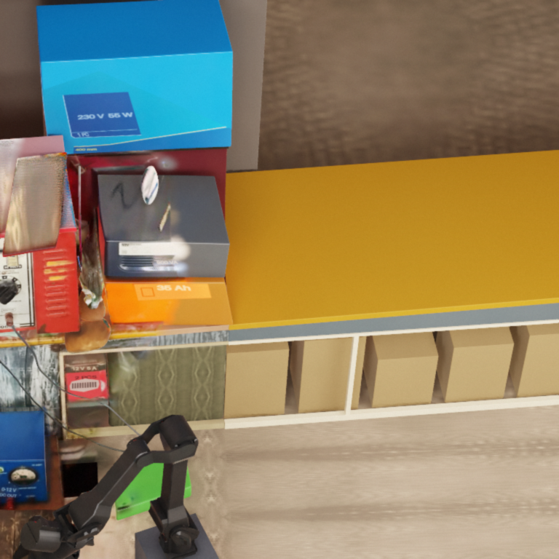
Operator: Along the viewing direction, how far away is the orange battery at (183, 307)?
Robot: approx. 14.1 feet
Operator: From this vantage point, how far off is the brownish-grey rectangular slab at (31, 204)?
Robot: approx. 13.2 feet
Operator: How far are the dark grey box at (148, 235) and the blue carton at (117, 52) from each other?
Robot: approx. 1.3 feet
Operator: Please estimate how far the brownish-grey rectangular slab at (31, 204) lies from the orange battery at (183, 307).
Robot: approx. 1.5 feet
Operator: Depth reading at pixel (188, 28)?
Robot: approx. 13.6 feet
Operator: Calculate the distance from pixel (188, 28) to pixel (54, 456).
Robot: approx. 3.6 feet
Operator: Guess how far the blue carton at (117, 52) is from the lens.
Robot: approx. 13.4 feet
